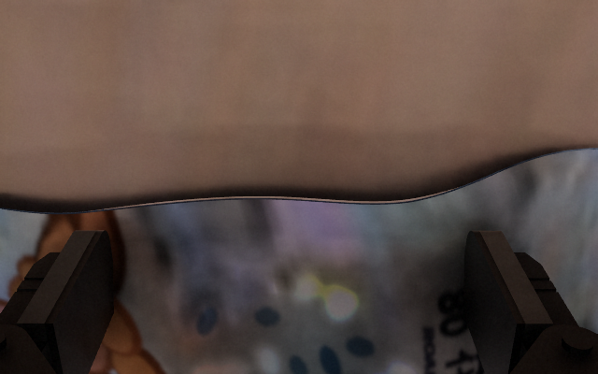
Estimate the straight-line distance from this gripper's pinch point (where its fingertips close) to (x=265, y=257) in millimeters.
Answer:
8

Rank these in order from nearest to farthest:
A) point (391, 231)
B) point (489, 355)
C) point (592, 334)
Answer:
point (592, 334) < point (489, 355) < point (391, 231)

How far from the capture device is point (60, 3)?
0.15 m

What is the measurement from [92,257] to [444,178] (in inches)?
3.47

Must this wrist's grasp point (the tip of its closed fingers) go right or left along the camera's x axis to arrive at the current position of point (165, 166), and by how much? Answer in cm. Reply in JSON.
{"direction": "left", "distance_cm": 3.1}

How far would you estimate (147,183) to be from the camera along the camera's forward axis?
17.1 centimetres

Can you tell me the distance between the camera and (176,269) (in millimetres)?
156

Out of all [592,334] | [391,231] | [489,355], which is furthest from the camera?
[391,231]

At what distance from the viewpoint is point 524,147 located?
0.17 metres

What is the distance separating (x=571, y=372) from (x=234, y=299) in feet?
0.25

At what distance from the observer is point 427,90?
16.0 centimetres

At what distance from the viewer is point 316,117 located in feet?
0.54

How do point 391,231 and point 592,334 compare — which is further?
point 391,231

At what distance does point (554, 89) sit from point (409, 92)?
3.5cm

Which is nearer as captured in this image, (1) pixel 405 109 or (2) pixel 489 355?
(2) pixel 489 355

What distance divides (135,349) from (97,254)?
28mm

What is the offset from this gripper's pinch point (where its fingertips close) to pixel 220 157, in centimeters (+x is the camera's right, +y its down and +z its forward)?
(-1.7, -2.3, 0.6)

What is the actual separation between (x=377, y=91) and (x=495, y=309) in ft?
0.19

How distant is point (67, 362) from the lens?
12.7 cm

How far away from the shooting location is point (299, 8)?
152 millimetres

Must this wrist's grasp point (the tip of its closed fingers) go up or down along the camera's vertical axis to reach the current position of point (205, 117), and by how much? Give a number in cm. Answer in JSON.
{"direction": "up", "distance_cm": 3.3}

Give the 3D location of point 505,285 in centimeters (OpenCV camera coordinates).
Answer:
(4.0, 1.9, 13.0)

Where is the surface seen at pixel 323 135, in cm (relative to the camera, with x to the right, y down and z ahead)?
(0.6, -1.3, 16.5)

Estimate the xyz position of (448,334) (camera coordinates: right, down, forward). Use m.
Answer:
(0.036, 0.035, 0.157)

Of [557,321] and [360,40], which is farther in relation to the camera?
[360,40]

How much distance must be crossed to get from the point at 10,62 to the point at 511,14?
0.386ft

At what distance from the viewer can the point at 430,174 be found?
0.17 metres
